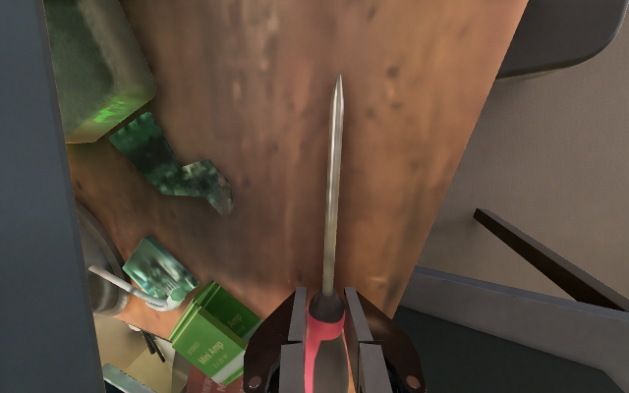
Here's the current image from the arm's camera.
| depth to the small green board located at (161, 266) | 6.3 inches. |
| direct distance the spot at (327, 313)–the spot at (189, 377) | 20.4 inches. |
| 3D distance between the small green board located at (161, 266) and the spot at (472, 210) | 39.6 inches. |
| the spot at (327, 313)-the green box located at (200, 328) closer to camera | The spot at (327, 313). |
